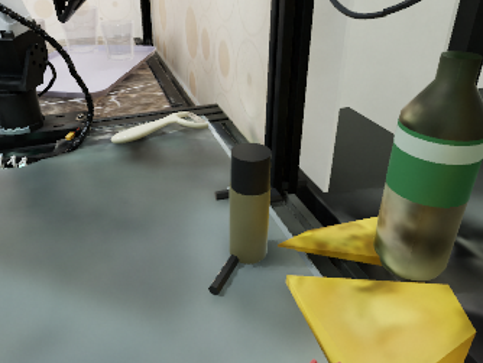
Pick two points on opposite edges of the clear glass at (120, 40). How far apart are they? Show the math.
Physical size: about 7.3 cm
Edges: (102, 40), (133, 40)
Size in the image = 133 - 102 = 31 px
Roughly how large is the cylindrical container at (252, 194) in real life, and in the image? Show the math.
Physical size: about 10.7 cm
Edges: (247, 264), (251, 143)
Size in the image = sqrt((251 - 247)^2 + (264 - 143)^2) = 121 px
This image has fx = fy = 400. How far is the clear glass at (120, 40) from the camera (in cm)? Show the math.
Depth = focal length * physical size / size in the image = 400 * 7.3 / 31 = 94.2 cm
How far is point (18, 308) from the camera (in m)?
0.316
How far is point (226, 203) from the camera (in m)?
0.434
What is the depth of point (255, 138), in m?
0.555
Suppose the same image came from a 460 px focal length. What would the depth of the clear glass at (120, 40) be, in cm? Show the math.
Depth = focal length * physical size / size in the image = 460 * 7.3 / 31 = 108.3 cm
